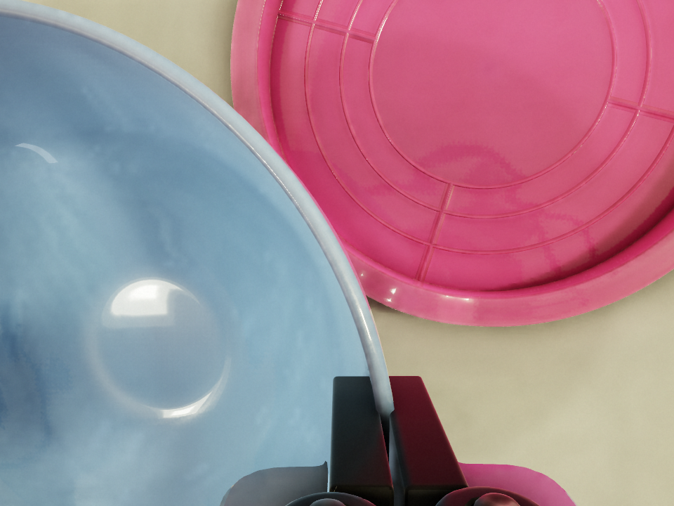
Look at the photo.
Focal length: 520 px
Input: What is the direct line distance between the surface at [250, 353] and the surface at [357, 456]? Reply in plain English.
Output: Going straight from the surface at [250, 353] to the surface at [357, 456] covers 9.1 cm.
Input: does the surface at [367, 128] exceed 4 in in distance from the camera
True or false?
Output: True
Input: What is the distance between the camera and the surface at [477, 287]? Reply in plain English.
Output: The surface at [477, 287] has a depth from the camera of 18.6 cm.
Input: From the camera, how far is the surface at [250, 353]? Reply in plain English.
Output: In this image, the depth of the surface at [250, 353] is roughly 15.0 cm.
